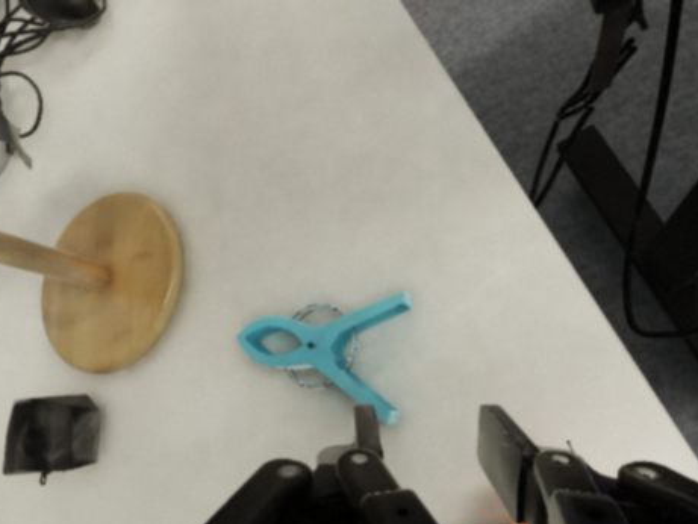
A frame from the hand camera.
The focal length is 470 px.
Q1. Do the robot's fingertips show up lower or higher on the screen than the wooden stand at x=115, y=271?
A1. lower

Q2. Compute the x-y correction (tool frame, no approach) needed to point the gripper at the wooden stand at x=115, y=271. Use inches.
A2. 9 inches left, 1 inch up

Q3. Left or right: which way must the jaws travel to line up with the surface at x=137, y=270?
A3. left

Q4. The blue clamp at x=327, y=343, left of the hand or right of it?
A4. left

